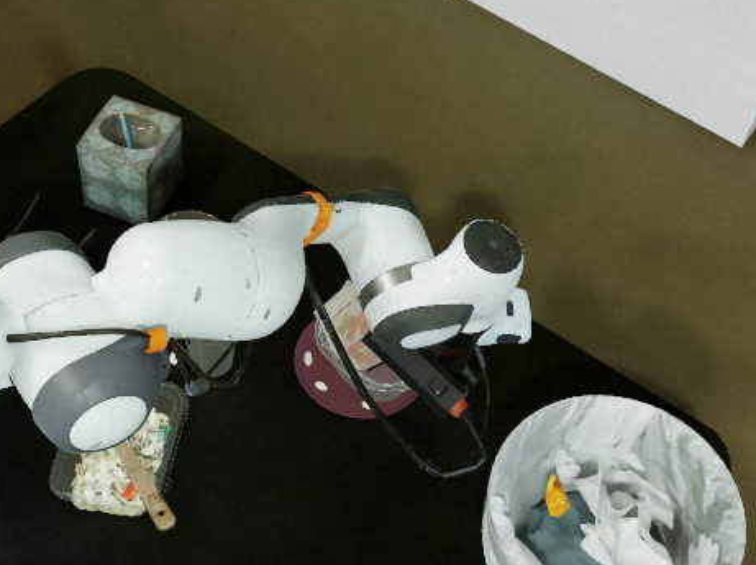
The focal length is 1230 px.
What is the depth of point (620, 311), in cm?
167.8
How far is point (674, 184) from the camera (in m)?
1.469
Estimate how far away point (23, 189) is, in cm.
182.8
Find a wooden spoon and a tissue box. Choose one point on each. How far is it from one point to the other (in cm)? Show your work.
Wooden spoon: at (135, 474), depth ≈ 149.1 cm
Tissue box: at (132, 185), depth ≈ 174.5 cm
Gap in the image plane ≈ 38.4 cm
Depth gap = 174.5 − 149.1 = 25.4 cm
Distance = √(gap in the image plane² + depth gap²) = √(38.4² + 25.4²) = 46.0 cm
